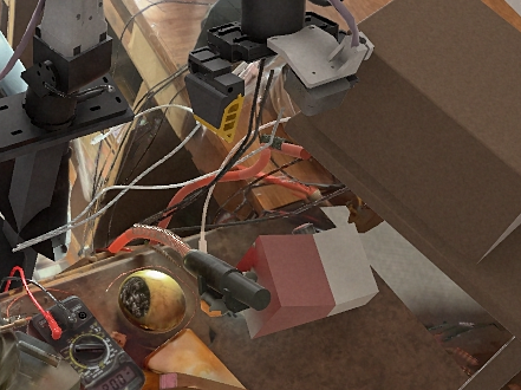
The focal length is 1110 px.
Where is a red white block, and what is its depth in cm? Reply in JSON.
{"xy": [312, 292], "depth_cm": 116.5}
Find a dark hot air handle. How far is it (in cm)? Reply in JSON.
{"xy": [259, 300], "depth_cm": 113.0}
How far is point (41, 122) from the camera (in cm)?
134.9
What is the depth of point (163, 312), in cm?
121.5
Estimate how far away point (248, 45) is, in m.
0.976
